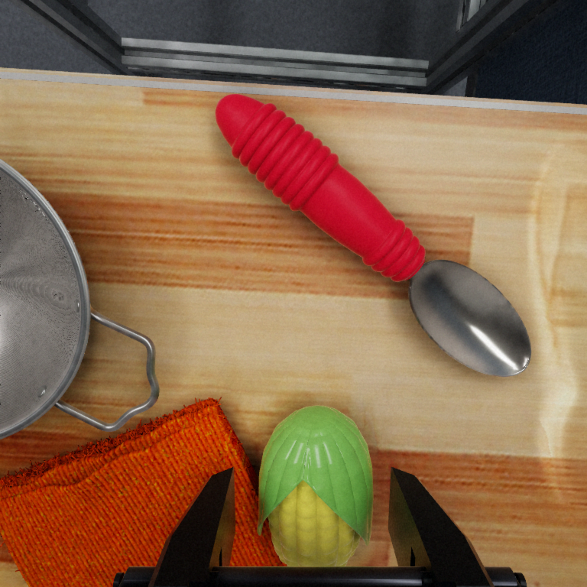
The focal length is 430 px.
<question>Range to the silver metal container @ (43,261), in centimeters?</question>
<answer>Approximately 15.3 centimeters</answer>
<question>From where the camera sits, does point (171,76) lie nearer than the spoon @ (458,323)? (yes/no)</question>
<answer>No</answer>
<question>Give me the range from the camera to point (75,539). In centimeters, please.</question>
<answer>Approximately 17.4 centimeters</answer>
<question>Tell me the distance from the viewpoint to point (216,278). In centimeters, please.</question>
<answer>Approximately 16.3 centimeters</answer>
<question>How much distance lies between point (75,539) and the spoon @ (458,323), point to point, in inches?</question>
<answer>Approximately 6.9 inches</answer>
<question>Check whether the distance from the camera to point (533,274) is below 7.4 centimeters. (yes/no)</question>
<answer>No</answer>
